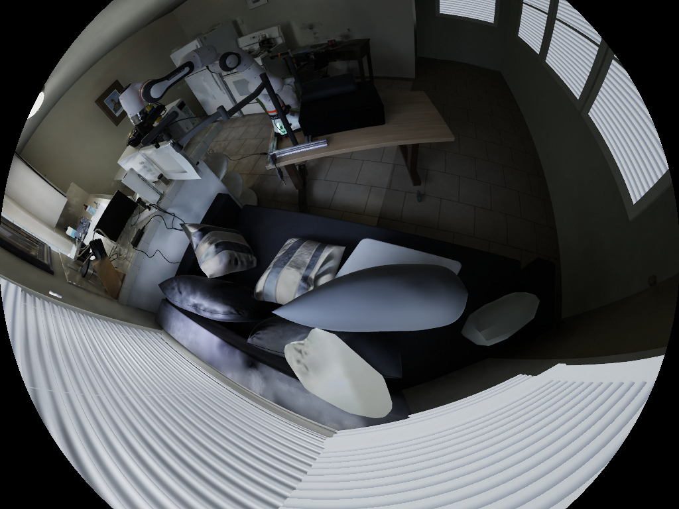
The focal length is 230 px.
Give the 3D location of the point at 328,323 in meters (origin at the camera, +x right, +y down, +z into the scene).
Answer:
(-0.028, 0.179, 0.589)

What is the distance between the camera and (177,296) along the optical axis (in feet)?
3.221

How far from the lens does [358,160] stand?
2.145 metres

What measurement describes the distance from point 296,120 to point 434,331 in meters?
1.440

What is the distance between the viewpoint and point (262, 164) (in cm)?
240.5

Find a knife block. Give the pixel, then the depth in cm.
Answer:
[112,274], 88.0 cm

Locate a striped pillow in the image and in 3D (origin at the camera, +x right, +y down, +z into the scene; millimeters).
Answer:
[217,242], at (-640, -65, 1122)

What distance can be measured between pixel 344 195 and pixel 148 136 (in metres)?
1.618

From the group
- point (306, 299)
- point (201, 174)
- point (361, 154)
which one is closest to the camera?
point (306, 299)

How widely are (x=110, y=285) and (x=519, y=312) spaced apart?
195.6 cm

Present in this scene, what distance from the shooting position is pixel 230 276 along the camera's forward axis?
4.600 ft

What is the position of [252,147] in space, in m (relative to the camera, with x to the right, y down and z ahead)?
(-1.080, -1.337, 2.588)

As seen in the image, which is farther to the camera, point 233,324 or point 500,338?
point 233,324

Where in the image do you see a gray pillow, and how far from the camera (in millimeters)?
[421,290], 571 millimeters

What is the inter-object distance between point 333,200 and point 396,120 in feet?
3.002

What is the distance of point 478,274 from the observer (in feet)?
3.636

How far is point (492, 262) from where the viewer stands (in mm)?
1113

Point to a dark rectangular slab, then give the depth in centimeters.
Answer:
(351,84), 117.9 centimeters

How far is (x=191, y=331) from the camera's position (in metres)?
0.949

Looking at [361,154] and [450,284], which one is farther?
[361,154]

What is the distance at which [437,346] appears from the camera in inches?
40.22
